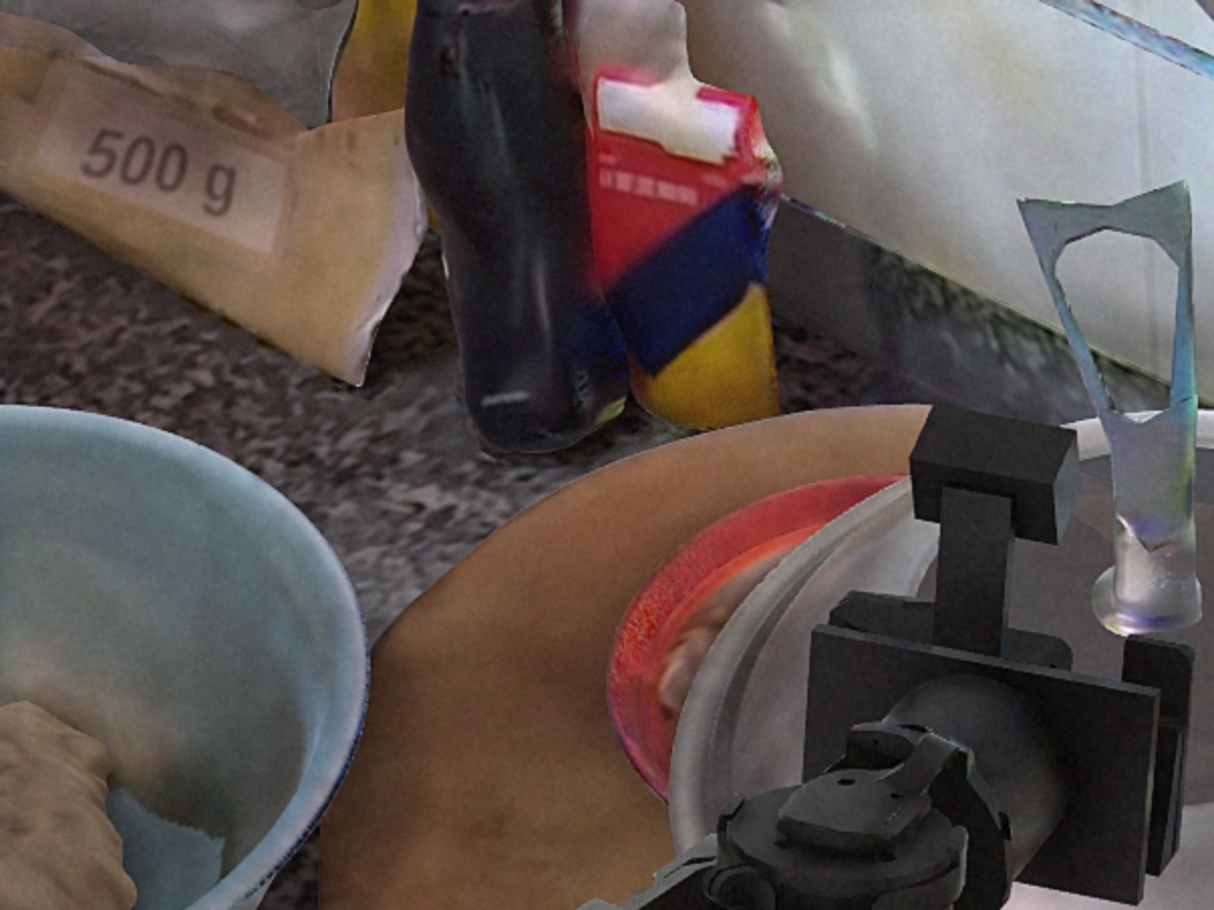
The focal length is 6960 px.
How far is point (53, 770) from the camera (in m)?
2.332
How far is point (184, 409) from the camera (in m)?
2.501
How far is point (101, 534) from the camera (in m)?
2.356
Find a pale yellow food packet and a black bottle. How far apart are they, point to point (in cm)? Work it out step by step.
Pale yellow food packet: at (224, 208), depth ≈ 253.6 cm
Black bottle: at (522, 135), depth ≈ 241.6 cm
Difference across the image ≈ 11.8 cm
Depth difference = 253.6 − 241.6 = 12.0 cm
Distance = √(difference across the image² + depth difference²) = √(11.8² + 12.0²) = 16.8 cm
